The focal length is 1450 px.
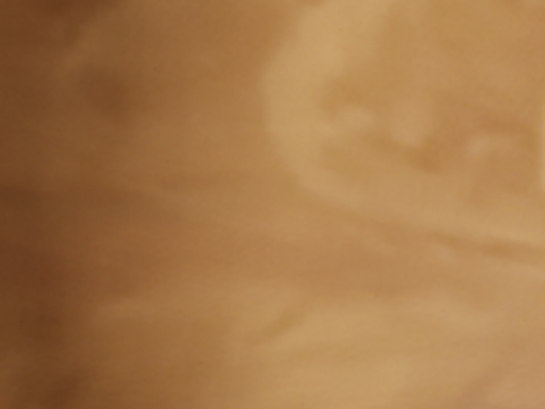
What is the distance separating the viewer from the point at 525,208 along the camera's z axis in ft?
0.37

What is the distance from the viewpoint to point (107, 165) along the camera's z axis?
0.11 m

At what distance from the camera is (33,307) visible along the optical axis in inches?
4.48

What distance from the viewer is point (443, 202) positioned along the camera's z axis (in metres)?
0.11

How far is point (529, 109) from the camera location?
0.369ft

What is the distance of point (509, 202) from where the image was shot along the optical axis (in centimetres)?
11.3

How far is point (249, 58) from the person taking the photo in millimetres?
112

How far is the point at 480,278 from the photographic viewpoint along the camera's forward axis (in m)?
0.11

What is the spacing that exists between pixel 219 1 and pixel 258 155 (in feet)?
0.04

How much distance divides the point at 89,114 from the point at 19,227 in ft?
0.03

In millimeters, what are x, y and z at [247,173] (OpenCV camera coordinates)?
(-2, -2, 113)

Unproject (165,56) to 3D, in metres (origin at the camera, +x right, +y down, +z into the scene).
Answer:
(-0.008, -0.011, 0.112)

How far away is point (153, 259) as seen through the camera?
0.11 m

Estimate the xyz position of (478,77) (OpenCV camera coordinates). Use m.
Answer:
(0.016, -0.010, 0.112)
